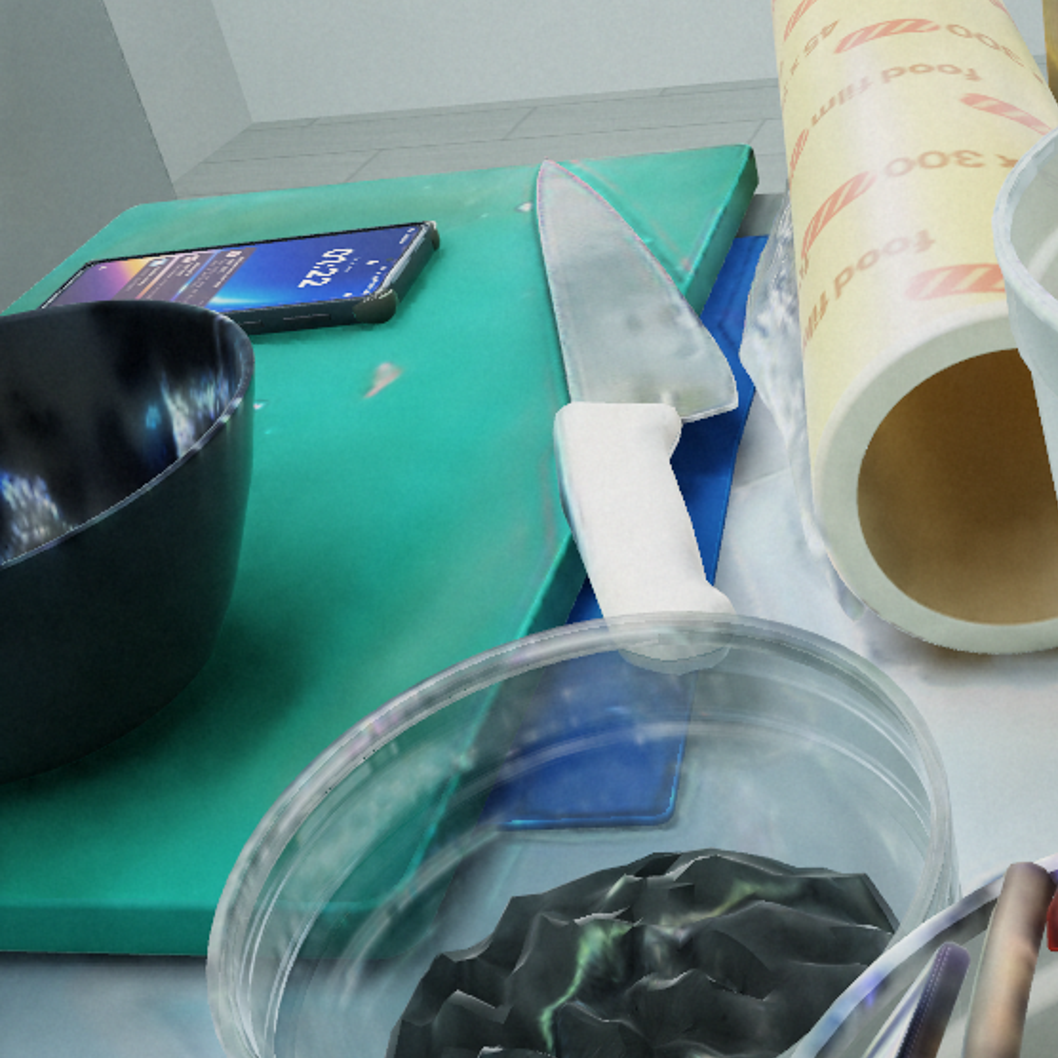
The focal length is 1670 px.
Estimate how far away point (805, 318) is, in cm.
47.9
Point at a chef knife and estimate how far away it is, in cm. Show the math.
Location: (640, 370)
Edge pixels: (569, 390), (734, 378)
Apparent size = √((734 − 569)² + (390 − 378)²) = 165 px
Real size ≈ 5.6 cm
Distance = focal length × real size / apparent size = 1670 × 5.6 / 165 = 56.7 cm
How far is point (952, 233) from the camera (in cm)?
43.1
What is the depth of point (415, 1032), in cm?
29.4
